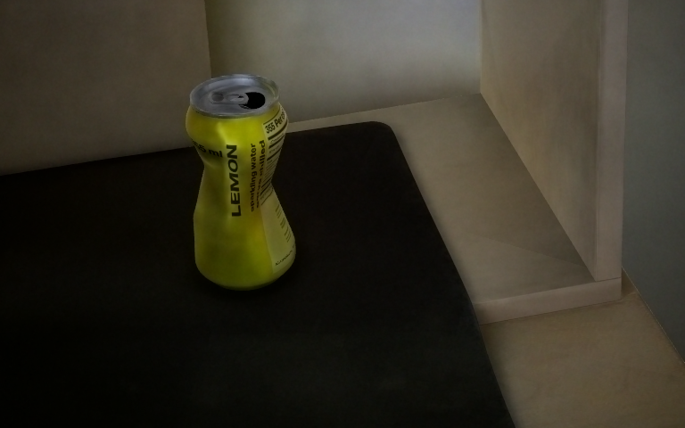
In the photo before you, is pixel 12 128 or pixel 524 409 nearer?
pixel 524 409

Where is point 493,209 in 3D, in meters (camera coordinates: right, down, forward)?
(0.097, -0.003, 1.315)

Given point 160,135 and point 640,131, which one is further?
point 640,131

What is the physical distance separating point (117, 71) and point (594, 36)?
35.0cm

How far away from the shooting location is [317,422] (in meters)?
1.16

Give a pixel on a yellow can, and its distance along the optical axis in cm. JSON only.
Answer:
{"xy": [254, 126], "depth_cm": 118.2}

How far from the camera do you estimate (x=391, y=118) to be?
142.2cm

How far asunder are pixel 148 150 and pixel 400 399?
311 mm

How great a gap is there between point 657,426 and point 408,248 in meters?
0.21

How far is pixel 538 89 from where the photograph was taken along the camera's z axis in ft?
4.25

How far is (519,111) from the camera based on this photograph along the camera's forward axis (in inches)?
53.09

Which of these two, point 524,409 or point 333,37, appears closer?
point 524,409

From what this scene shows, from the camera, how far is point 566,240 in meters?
1.28

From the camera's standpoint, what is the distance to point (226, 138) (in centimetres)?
118.0

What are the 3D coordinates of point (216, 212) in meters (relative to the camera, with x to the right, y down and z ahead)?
(-0.075, -0.001, 1.211)

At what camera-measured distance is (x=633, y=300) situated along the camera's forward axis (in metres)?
1.25

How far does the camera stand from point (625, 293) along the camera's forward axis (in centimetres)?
125.7

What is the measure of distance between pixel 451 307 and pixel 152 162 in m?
0.27
